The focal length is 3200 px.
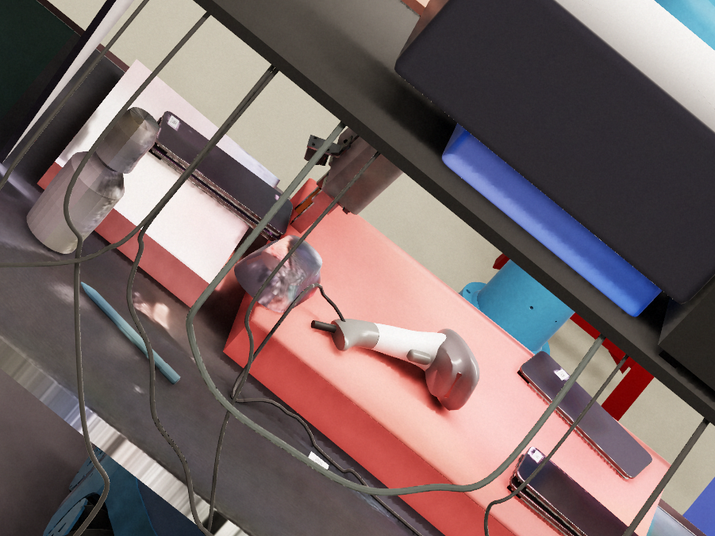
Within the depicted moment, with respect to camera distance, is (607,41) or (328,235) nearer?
(607,41)

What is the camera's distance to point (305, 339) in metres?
3.247

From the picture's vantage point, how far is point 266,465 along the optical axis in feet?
10.270

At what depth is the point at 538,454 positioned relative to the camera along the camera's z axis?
10.982ft

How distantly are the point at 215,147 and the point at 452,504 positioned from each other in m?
0.481

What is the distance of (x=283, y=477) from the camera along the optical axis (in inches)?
123.44

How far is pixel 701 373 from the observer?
9.407 ft

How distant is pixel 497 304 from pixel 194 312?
1024 millimetres

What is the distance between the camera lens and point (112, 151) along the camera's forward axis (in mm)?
3105

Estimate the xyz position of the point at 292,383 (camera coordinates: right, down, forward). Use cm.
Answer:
(-6.6, 11.7, 323.0)

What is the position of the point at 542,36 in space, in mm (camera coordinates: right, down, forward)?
(160, -201, 2774)

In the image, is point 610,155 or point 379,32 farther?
point 379,32

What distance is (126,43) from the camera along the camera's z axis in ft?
17.538

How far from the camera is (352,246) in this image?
3.461m

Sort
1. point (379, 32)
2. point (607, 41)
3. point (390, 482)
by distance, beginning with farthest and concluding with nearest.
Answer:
point (390, 482)
point (379, 32)
point (607, 41)

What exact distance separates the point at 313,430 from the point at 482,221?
18.45 inches

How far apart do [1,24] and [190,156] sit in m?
0.255
